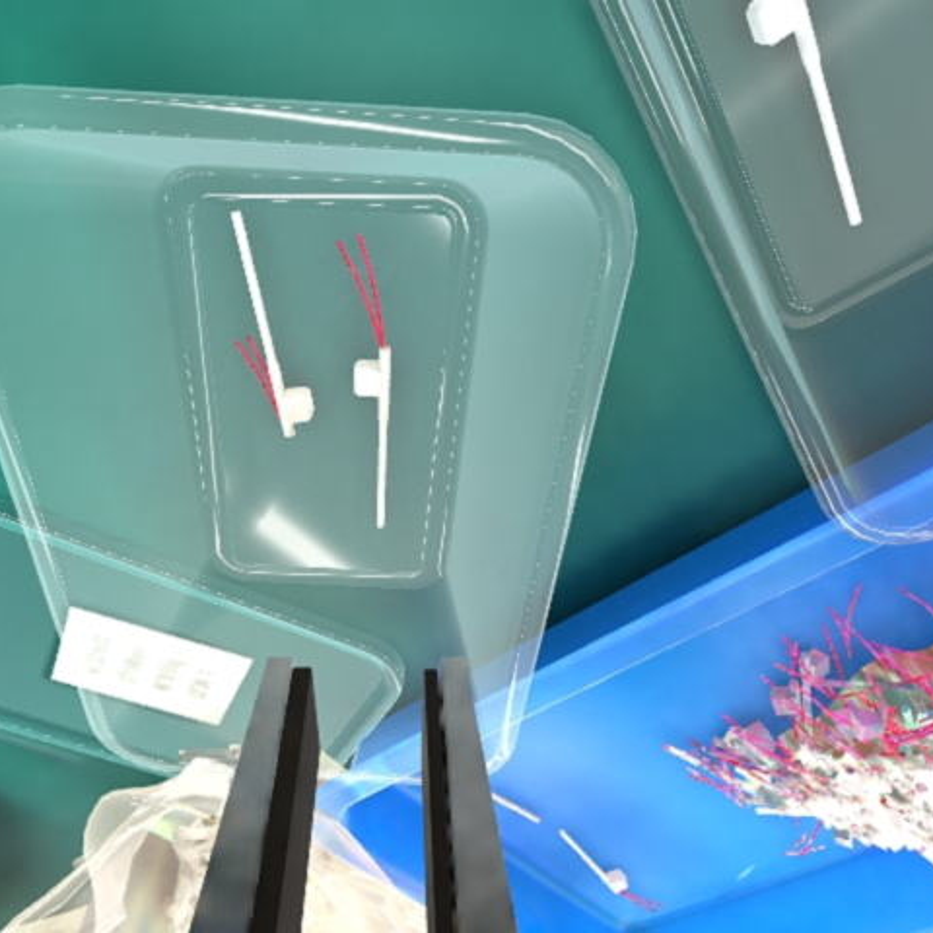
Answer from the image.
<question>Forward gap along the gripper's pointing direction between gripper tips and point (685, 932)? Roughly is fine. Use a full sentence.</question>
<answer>Moving straight along its axis, the tool tip reaches the level of point (685, 932) after 8cm.</answer>
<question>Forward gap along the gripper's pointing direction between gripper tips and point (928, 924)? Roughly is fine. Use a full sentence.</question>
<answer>Moving straight along its axis, the tool tip reaches the level of point (928, 924) after 6cm.</answer>
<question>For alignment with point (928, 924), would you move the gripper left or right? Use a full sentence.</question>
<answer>To line up with point (928, 924), the gripper must shift right.</answer>
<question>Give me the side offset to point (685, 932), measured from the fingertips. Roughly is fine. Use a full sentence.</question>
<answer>Centering the tool tip on point (685, 932) calls for a sideways translation of 16cm to the right.</answer>
